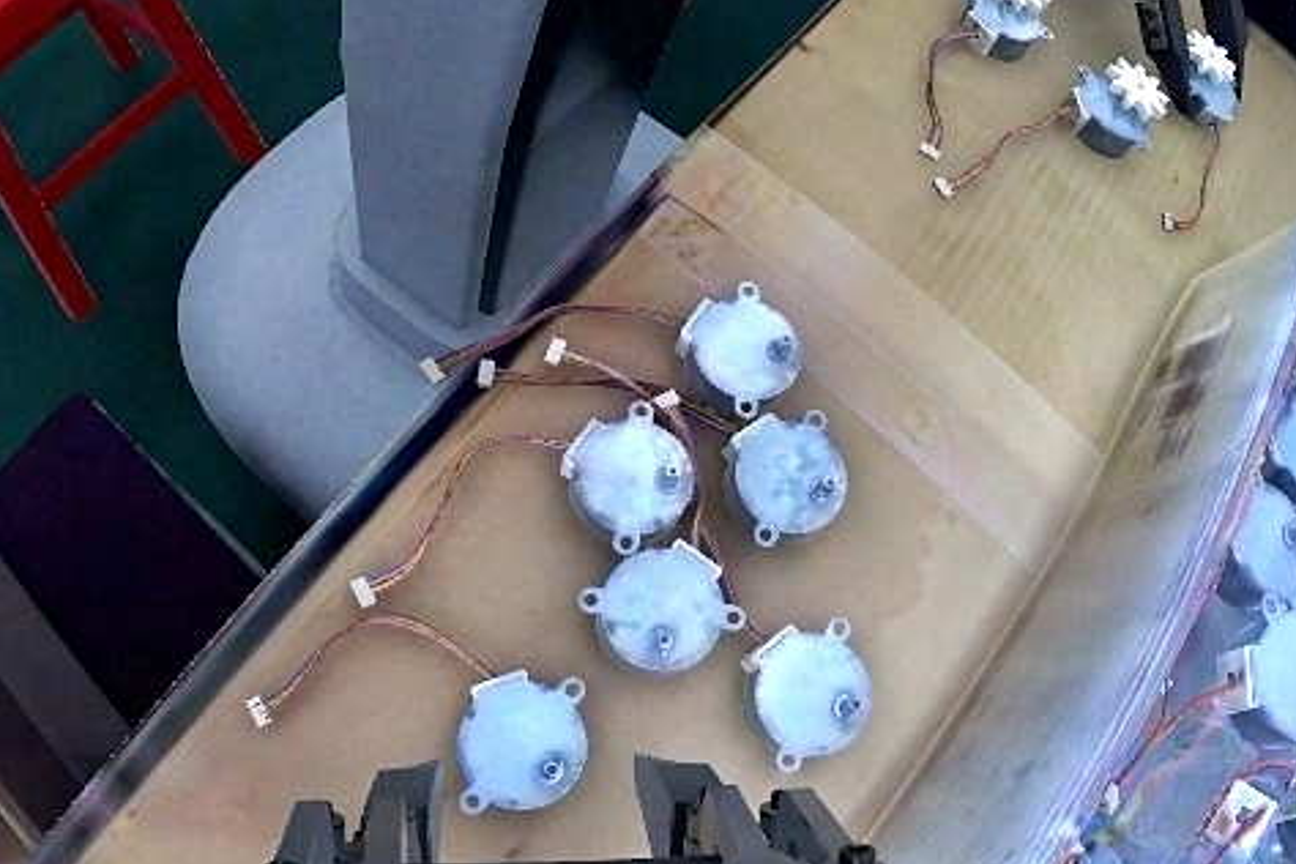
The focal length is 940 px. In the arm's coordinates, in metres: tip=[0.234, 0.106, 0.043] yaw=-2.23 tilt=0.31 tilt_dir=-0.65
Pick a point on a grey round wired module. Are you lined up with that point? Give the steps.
Grey round wired module: at (515, 725)
Where the gripper would land: (533, 764)
Error right in the image ≈ -0.005 m
Error up in the image ≈ 0.011 m
Image right, in the arm's axes = (cos(yaw), sin(yaw)) = (cos(-2.23), sin(-2.23)) = (-0.612, -0.790)
Image up, in the arm's axes = (-sin(yaw), cos(yaw)) = (0.790, -0.612)
Move = error right · image right + error up · image up = -0.005 · (-0.612, -0.790) + 0.011 · (0.790, -0.612) = (0.012, -0.003) m
Goal = tip + move = (0.234, 0.106) + (0.012, -0.003) = (0.246, 0.103) m
Distance to move = √(0.012² + (-0.003)²) = 0.012 m
Lined up (within 0.02 m)? 0.012 < 0.02, so yes
